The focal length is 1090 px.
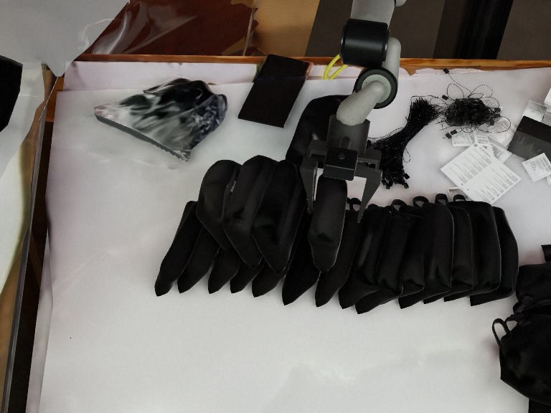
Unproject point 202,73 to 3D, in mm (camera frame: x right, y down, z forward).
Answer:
(-126, -231, 1894)

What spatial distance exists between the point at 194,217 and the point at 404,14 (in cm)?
155.8

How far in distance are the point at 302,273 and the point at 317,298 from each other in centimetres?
6.3

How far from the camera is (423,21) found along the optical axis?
300.0 cm

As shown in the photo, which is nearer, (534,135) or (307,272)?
(307,272)

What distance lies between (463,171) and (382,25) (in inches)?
15.16

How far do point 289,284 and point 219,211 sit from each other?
0.16m

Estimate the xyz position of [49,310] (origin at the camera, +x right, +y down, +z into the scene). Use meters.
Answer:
(-0.336, 0.154, 1.622)

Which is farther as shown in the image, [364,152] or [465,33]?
[465,33]

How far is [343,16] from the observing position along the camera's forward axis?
3.00 metres

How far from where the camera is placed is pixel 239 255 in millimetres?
1559

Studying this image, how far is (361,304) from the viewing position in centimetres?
160.9

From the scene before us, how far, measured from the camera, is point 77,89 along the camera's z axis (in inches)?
73.39

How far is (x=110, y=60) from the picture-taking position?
1.90 m

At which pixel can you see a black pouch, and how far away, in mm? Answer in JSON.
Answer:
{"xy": [330, 219], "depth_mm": 1533}

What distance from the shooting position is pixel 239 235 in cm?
151.8

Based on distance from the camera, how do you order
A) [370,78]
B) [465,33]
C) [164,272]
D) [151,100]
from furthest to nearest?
1. [465,33]
2. [151,100]
3. [164,272]
4. [370,78]

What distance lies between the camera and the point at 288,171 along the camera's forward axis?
1.59 meters
